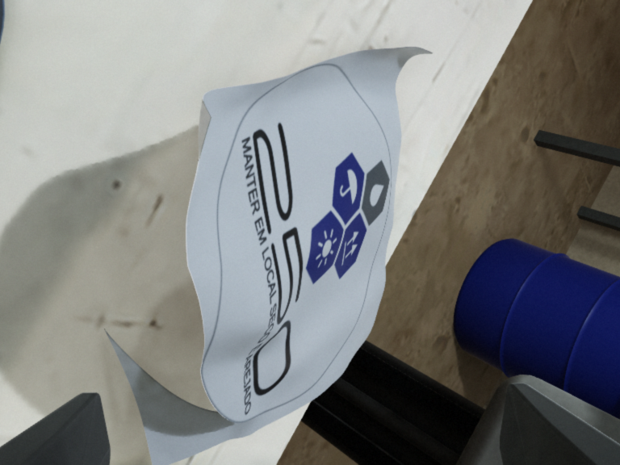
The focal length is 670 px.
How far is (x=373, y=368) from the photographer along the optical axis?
624mm

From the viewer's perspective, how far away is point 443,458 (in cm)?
55.1

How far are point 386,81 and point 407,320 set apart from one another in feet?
6.066

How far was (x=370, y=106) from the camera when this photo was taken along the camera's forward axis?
0.244 m

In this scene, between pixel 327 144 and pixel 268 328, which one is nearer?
pixel 268 328

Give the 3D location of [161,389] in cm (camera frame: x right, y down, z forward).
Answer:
(-4.5, 4.7, 20.3)

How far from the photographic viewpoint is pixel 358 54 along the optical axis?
0.726 feet

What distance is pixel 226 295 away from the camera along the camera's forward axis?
16.7 centimetres

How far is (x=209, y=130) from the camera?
159mm

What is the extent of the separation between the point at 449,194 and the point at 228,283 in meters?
1.881

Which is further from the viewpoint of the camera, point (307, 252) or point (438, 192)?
point (438, 192)

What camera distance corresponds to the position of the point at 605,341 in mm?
1861

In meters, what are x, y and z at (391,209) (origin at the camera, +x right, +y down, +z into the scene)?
(0.034, -0.009, 0.273)

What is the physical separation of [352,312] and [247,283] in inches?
3.60

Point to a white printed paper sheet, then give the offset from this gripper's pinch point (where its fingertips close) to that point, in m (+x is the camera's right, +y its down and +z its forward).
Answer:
(265, 286), offset (-0.012, -0.016, 0.073)

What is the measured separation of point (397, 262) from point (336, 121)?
1.724m

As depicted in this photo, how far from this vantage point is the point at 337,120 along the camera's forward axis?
222mm

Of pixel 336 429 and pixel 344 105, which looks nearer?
pixel 344 105
